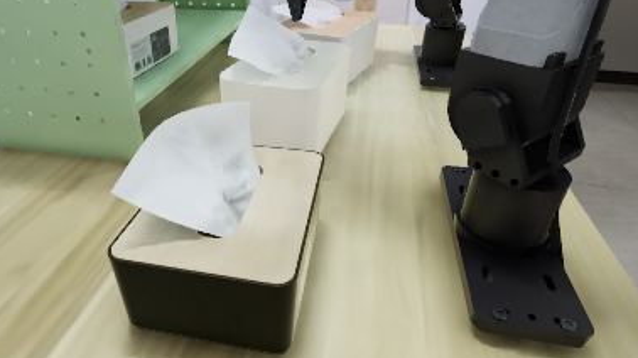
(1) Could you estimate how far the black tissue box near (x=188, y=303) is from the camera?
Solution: about 24.9 cm
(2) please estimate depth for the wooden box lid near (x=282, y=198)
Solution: about 30.3 cm
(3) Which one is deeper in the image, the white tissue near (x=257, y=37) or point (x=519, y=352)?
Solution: the white tissue near (x=257, y=37)
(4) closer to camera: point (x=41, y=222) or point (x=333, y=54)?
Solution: point (x=41, y=222)
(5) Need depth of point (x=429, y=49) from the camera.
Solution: about 72.7 cm
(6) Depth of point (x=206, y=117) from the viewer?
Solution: about 30.7 cm
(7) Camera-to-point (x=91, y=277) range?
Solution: about 30.8 cm
